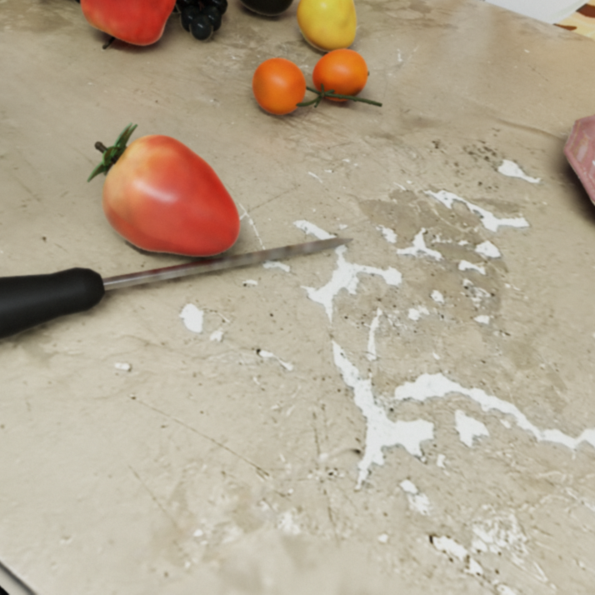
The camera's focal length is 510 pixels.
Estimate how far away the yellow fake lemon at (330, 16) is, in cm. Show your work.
Physical size ≈ 5.2 cm
Edge pixels: (297, 23), (355, 11)
Size in the image = sqrt((355 - 297)^2 + (23 - 11)^2) = 59 px
Depth = focal length * physical size / size in the image = 510 * 5.2 / 59 = 44.9 cm
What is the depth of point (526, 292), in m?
0.30
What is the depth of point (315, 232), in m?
0.31
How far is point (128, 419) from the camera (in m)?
0.22
